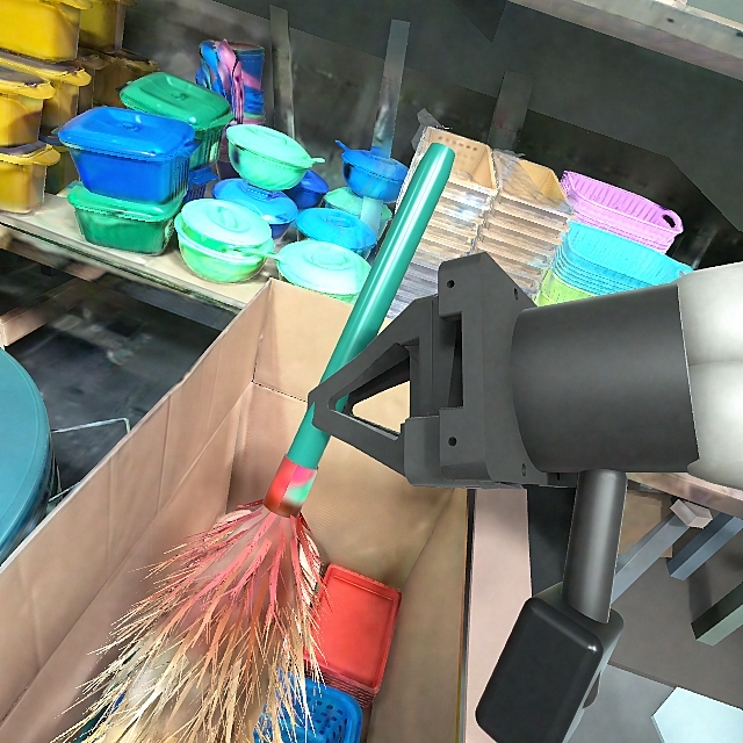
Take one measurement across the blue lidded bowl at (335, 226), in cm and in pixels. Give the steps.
Actual span ≈ 18.5 cm
Opposite edges: (297, 216), (376, 238)
Apparent span = sqrt((376 - 297)^2 + (238 - 216)^2) = 82 px
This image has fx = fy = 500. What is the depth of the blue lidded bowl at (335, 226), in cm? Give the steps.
Distance from the camera = focal length * actual span / apparent span = 500 * 18.5 / 82 = 112.8 cm
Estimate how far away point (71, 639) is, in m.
0.554
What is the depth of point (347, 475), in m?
1.017
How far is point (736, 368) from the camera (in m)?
0.129
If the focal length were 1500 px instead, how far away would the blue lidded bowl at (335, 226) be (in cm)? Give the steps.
Distance from the camera = focal length * actual span / apparent span = 1500 * 18.5 / 82 = 338.4 cm
